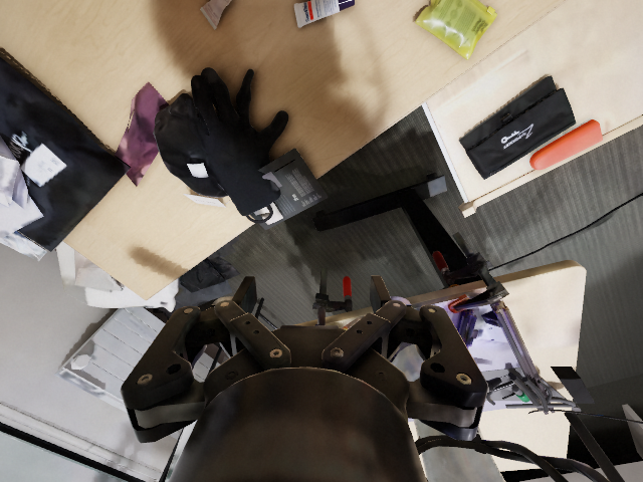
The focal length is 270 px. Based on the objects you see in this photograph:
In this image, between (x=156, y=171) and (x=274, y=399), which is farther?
(x=156, y=171)

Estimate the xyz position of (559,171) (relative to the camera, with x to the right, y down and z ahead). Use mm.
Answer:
(1090, -320, 1216)

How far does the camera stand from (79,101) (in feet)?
1.51

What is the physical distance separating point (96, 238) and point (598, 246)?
2.14m

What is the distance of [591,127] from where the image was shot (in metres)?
0.49

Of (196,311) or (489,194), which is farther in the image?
(489,194)

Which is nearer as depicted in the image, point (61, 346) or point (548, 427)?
point (548, 427)

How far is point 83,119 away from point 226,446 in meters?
0.64

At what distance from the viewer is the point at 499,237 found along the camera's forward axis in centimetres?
140.6

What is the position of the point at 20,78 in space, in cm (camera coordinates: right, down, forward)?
(-48.2, -26.0, 42.5)

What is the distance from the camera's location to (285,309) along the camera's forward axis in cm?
176.3

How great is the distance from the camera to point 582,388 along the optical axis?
2.136 feet

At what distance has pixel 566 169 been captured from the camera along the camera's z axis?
121.0 centimetres

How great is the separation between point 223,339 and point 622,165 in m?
1.79

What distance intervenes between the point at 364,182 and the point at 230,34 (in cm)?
95.2

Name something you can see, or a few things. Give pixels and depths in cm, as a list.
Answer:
- black pouch (536,117): 48.3 cm
- white tube (304,10): 37.6 cm
- purple cloth (142,152): 49.2 cm
- black cloth (56,164): 48.0 cm
- black gloves (225,164): 44.9 cm
- yellow green translucent packet (463,35): 37.0 cm

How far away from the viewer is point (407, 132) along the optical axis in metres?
1.16

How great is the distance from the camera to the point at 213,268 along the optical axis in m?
1.53
